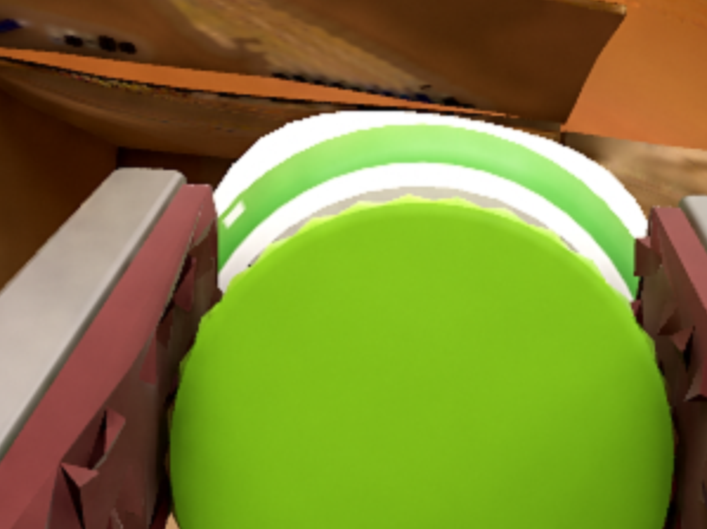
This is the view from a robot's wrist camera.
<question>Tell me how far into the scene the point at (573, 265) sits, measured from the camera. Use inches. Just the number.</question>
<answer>2.3</answer>
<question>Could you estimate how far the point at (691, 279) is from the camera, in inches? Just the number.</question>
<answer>2.4</answer>
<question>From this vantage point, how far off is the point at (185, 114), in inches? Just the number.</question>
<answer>14.8</answer>
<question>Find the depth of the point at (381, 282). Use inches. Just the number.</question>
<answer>2.4</answer>
